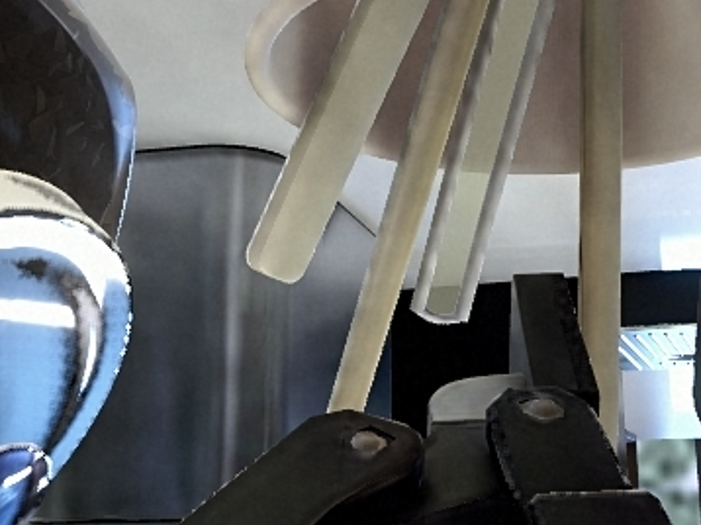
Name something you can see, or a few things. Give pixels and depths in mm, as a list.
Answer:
- cream utensil (470, 157): 205 mm
- wooden chopstick (604, 192): 204 mm

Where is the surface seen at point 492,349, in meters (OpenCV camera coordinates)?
(0.099, 0.060, 0.835)

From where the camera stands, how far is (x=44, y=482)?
11.08 inches

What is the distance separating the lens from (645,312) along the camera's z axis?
0.803 meters

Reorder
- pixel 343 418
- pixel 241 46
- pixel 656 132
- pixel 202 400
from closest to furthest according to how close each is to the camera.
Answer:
pixel 343 418 → pixel 656 132 → pixel 241 46 → pixel 202 400

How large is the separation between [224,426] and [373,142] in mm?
344

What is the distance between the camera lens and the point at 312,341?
1.932 ft

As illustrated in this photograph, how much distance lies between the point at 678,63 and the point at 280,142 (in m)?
0.364

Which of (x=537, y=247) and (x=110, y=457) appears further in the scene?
(x=537, y=247)

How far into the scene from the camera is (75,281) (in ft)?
0.946

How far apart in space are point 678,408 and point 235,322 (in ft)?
4.013

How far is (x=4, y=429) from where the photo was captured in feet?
0.984

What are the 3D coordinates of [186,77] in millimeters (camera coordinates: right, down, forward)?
(-64, -73, 478)

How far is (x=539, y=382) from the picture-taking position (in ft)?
0.443

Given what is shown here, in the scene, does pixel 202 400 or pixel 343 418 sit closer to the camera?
pixel 343 418

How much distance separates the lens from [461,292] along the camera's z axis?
8.23 inches

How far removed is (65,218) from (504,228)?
456 mm

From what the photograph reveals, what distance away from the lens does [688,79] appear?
20.0 cm
